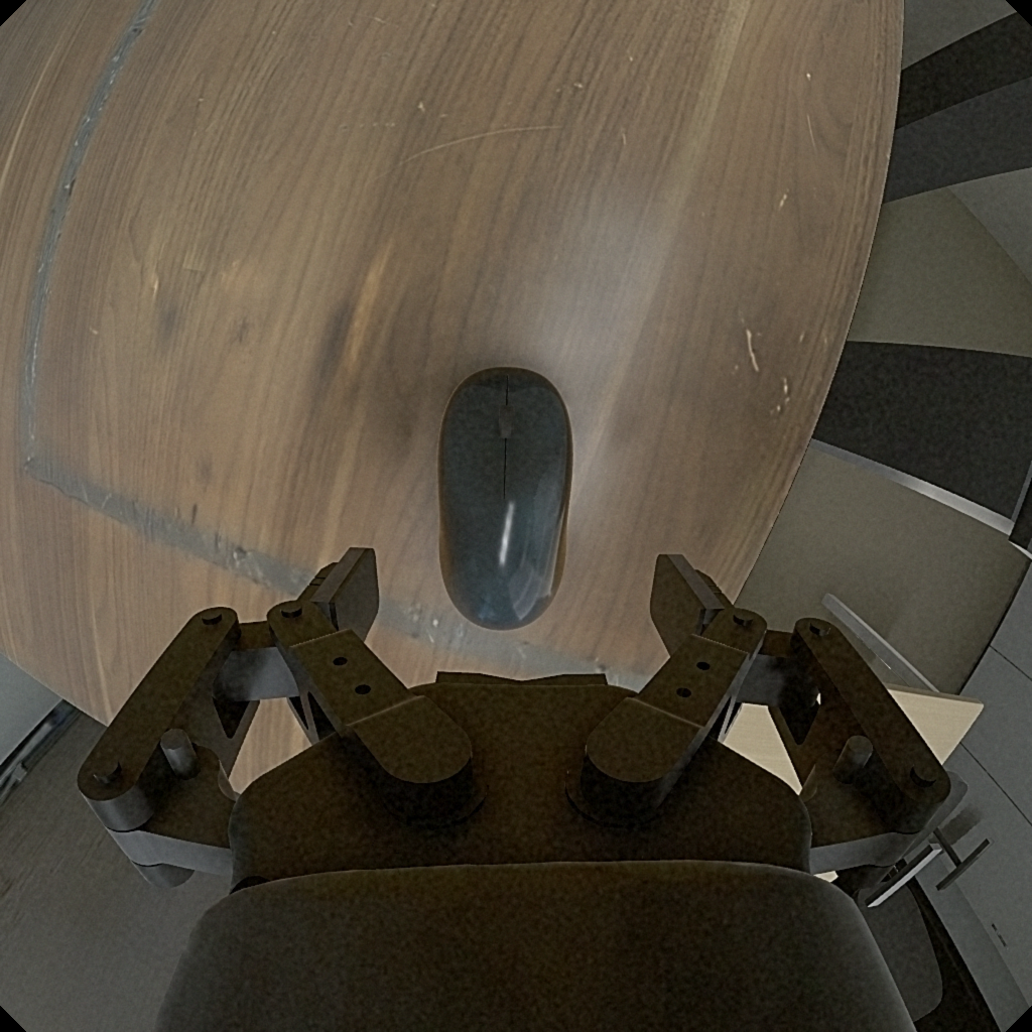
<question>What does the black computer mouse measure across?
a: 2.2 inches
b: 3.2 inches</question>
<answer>a</answer>
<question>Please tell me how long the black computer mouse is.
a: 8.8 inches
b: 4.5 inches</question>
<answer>b</answer>
